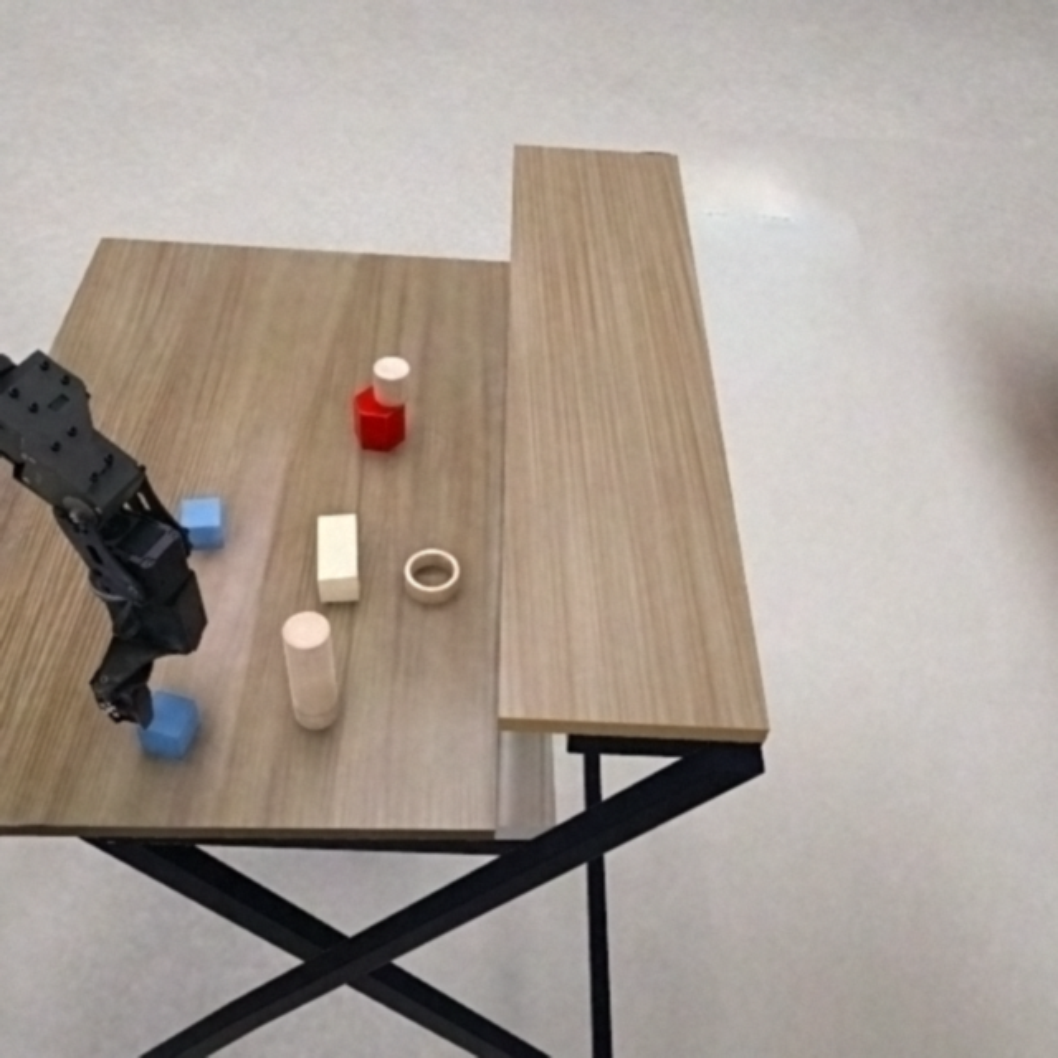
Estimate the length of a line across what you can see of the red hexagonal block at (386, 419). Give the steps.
Actual span ≈ 4.1 cm
Edges: (353, 419), (405, 419)
Apparent span = 405 - 353 = 52 px
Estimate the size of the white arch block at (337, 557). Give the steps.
Actual span ≈ 6.6 cm
Edges: (337, 515), (339, 601)
Apparent span = sqrt((339 - 337)^2 + (601 - 515)^2) = 86 px
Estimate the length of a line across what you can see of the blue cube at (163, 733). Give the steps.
Actual span ≈ 4.1 cm
Edges: (154, 753), (182, 697)
Apparent span = sqrt((182 - 154)^2 + (753 - 697)^2) = 63 px
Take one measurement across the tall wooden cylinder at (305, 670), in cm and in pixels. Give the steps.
Actual span ≈ 2.9 cm
Edges: (287, 673), (333, 667)
Apparent span = sqrt((333 - 287)^2 + (673 - 667)^2) = 46 px
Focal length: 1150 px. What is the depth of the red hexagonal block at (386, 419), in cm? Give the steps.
Depth = focal length * actual span / apparent span = 1150 * 4.1 / 52 = 90.7 cm
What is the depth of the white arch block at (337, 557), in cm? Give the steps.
Depth = focal length * actual span / apparent span = 1150 * 6.6 / 86 = 88.3 cm
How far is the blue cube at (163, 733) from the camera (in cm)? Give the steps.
Depth = focal length * actual span / apparent span = 1150 * 4.1 / 63 = 74.8 cm
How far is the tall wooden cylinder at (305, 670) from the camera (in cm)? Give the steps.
Depth = focal length * actual span / apparent span = 1150 * 2.9 / 46 = 72.5 cm
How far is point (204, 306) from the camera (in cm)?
106.6
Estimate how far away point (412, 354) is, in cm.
103.7
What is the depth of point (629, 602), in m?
0.691
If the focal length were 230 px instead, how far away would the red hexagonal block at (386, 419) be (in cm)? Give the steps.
Depth = focal length * actual span / apparent span = 230 * 4.1 / 52 = 18.1 cm
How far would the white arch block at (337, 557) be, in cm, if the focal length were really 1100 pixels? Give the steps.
Depth = focal length * actual span / apparent span = 1100 * 6.6 / 86 = 84.4 cm
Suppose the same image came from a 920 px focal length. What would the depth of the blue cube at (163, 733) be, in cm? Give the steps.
Depth = focal length * actual span / apparent span = 920 * 4.1 / 63 = 59.9 cm
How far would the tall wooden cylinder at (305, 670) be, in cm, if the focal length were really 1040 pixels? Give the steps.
Depth = focal length * actual span / apparent span = 1040 * 2.9 / 46 = 65.6 cm
